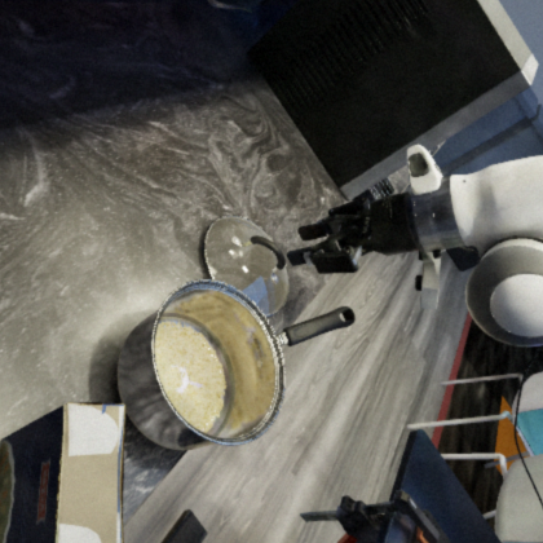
Who's closer to the camera, the blue pasta box located at column 65, row 455 or the silver pan located at column 251, row 396?
1. the silver pan
2. the blue pasta box
Answer: 2
Depth of the spot at column 3, row 353 from the viewer?
1. 0.166 m
2. 0.473 m
3. 0.280 m
4. 0.098 m
Answer: 2
Please estimate how far the spot at column 260, row 515 lies from the silver pan located at column 251, row 396.
1. 1.245 m
2. 0.785 m
Answer: 1
Which is nearer to the camera, would you say: the spot at column 67, row 122 or the spot at column 260, row 515?
1. the spot at column 260, row 515
2. the spot at column 67, row 122
Answer: 2
The spot at column 365, row 158 is further than the spot at column 34, row 480 by how much?
1. 0.641 m
2. 1.174 m
Answer: 1
Let me know the depth of the spot at column 444, row 500.
1. 0.896 m
2. 1.263 m
Answer: 1
please estimate depth for the spot at column 188, row 36
1. 0.413 m
2. 0.909 m
3. 0.188 m
4. 0.086 m
Answer: 2
